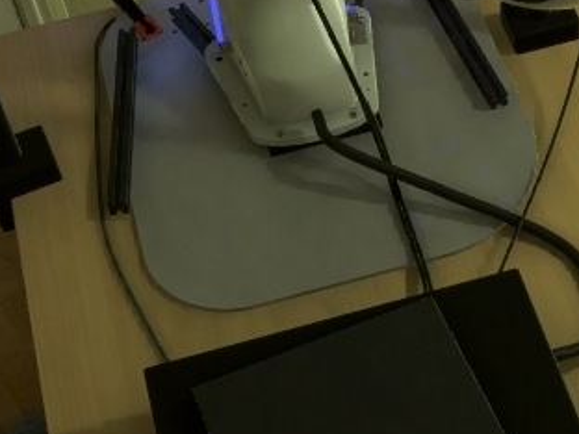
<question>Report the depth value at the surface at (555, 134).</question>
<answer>Depth: 1.60 m.</answer>
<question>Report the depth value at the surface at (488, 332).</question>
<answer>Depth: 1.39 m.</answer>
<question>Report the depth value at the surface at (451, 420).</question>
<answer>Depth: 1.31 m.</answer>
